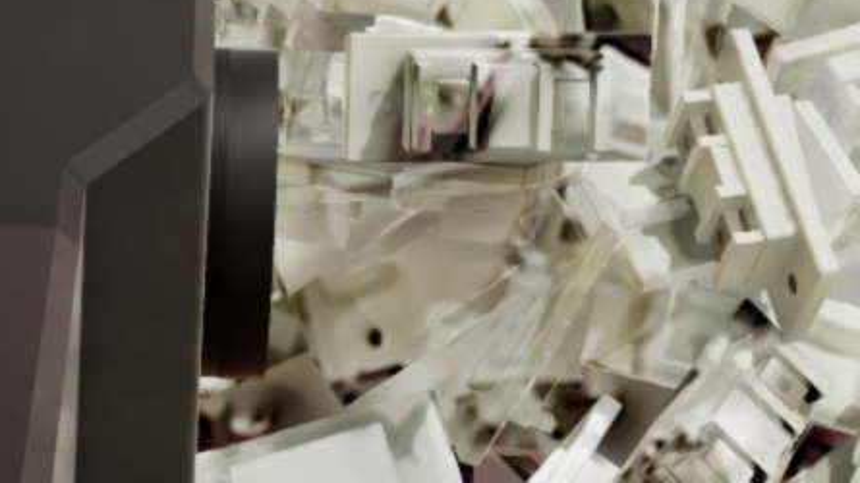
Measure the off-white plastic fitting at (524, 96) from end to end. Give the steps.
Physical span ≈ 5.6 cm
Edges: (344, 96), (649, 96)
Span in the image = 649 − 344 = 305 px
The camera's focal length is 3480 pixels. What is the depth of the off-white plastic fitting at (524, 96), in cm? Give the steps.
Distance from the camera = focal length × physical span ÷ span in the image = 3480 × 5.6 ÷ 305 = 63.9 cm
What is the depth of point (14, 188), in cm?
30.5
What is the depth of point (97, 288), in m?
0.316
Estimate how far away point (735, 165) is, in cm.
63.7
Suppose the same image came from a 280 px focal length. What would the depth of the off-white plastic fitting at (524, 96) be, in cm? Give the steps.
Distance from the camera = focal length × physical span ÷ span in the image = 280 × 5.6 ÷ 305 = 5.1 cm
